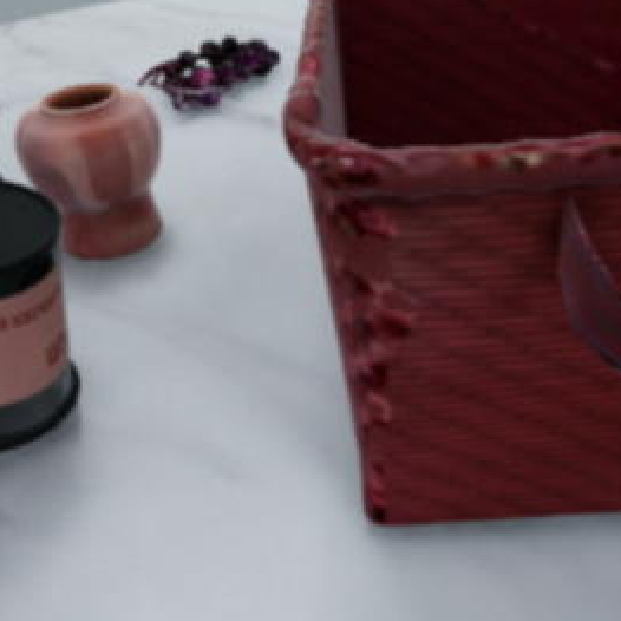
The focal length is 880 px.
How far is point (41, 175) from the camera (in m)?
0.555
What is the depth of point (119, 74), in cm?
93.2
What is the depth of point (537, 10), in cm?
57.9
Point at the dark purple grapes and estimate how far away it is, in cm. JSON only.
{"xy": [230, 53], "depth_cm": 86.4}
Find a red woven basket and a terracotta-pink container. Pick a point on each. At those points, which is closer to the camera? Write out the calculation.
Red woven basket: pixel (579, 249), depth ~ 24.4 cm
Terracotta-pink container: pixel (109, 133), depth ~ 54.4 cm
Comparison: 24.4 < 54.4
Closer to the camera: red woven basket
